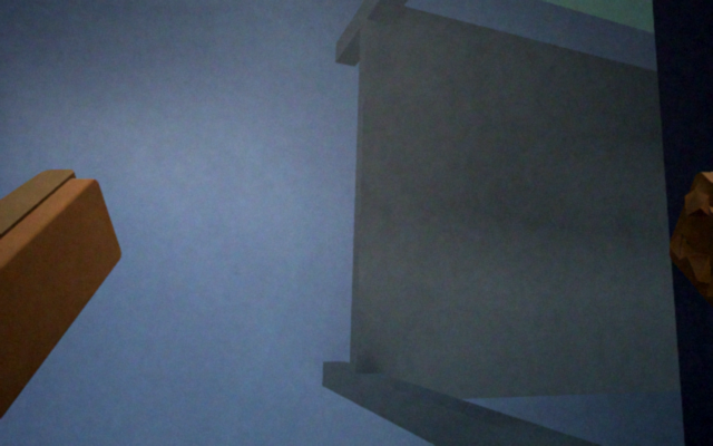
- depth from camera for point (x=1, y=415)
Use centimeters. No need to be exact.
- 5 centimetres, roughly.
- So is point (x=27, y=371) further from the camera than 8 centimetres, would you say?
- No
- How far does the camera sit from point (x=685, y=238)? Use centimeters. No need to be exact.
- The depth is 6 centimetres.
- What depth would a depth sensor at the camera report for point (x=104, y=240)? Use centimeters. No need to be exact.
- It's 6 centimetres away.
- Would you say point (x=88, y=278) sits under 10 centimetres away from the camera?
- Yes
